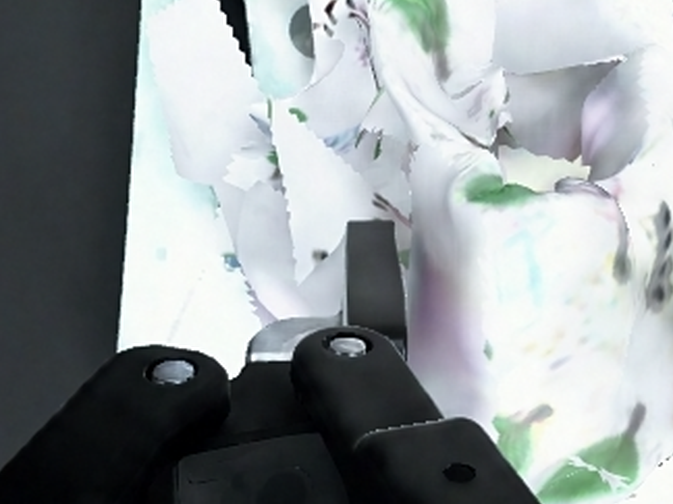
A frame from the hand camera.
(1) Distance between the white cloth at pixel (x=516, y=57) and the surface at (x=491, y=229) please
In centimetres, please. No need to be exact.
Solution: 8
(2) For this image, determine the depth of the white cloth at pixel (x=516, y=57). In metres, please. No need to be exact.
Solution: 0.20
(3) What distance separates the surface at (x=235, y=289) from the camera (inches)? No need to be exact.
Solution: 11
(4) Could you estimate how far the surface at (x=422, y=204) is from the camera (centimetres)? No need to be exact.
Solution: 15
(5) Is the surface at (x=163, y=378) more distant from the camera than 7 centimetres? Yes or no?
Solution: Yes.
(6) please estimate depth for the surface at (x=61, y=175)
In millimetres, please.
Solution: 278
